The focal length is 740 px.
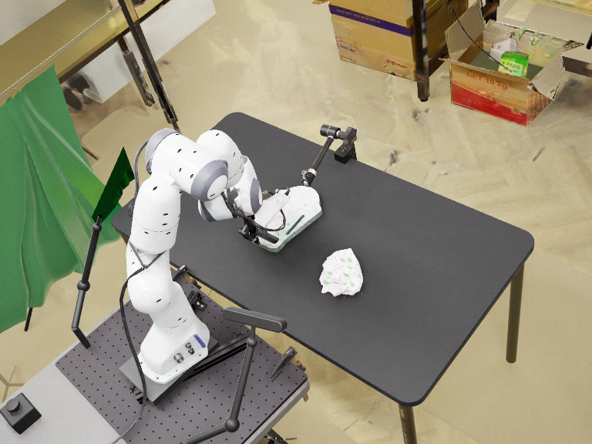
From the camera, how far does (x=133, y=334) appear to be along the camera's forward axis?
2.279 metres

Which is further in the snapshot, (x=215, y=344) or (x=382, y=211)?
(x=382, y=211)

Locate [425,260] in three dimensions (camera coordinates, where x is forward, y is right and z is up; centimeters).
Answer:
(226.7, 39.6, -11.7)

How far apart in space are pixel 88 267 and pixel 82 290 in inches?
3.45

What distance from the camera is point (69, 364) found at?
7.374 ft

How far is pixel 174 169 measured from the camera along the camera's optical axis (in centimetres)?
172.1

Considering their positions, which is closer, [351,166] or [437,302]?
[437,302]

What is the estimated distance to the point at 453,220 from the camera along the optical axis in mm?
2349

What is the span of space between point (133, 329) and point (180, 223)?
437 millimetres

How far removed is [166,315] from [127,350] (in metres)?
0.340

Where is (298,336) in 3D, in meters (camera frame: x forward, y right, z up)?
(2.165, 0.008, -0.336)

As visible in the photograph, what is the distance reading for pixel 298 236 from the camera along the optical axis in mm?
2425

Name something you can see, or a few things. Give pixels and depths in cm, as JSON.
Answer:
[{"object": "white cloth", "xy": [333, 280], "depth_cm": 225.6}]

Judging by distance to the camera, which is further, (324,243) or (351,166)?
(351,166)

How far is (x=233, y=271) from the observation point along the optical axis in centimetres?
237.5

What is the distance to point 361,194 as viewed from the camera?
8.197ft

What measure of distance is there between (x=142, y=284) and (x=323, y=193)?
0.890 metres

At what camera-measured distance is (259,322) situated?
179.8cm
